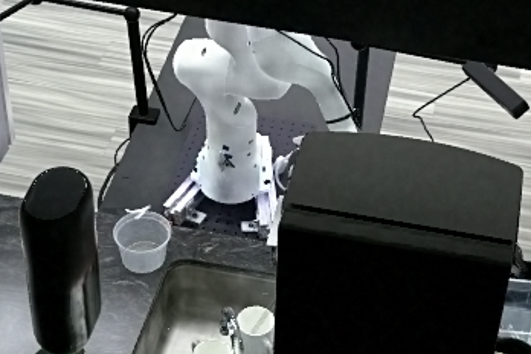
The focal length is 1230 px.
[request] Determine whether the clear plastic tub at (138,257) is narrower than 0.05 m.
[reply] no
[request] Please report the distance between the lens and the clear plastic tub at (138,257). Tell me briefly.
[reply] It's roughly 2.49 m from the lens.
